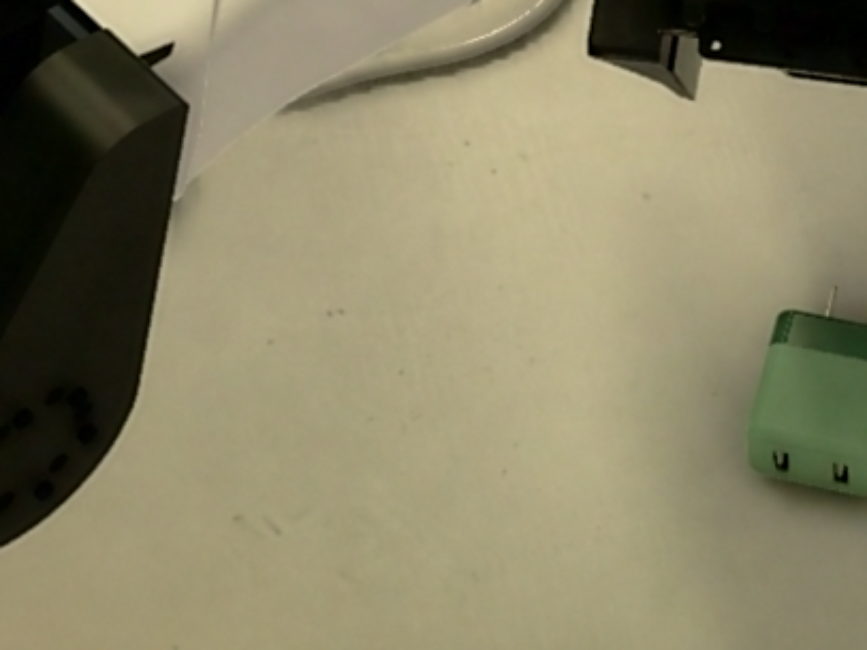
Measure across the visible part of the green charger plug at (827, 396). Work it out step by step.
Physical span ≈ 5.0 cm
Opposite edges: (806, 482), (847, 320)
Apparent span = √((847 - 806)² + (482 - 320)²) = 167 px
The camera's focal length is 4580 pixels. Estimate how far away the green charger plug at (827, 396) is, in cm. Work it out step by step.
Depth = focal length × physical span / apparent span = 4580 × 5.0 / 167 = 137.1 cm
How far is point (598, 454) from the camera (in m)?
1.388
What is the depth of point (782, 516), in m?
1.374
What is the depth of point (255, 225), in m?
1.439
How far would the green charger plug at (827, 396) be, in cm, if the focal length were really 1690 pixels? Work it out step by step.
Depth = focal length × physical span / apparent span = 1690 × 5.0 / 167 = 50.6 cm
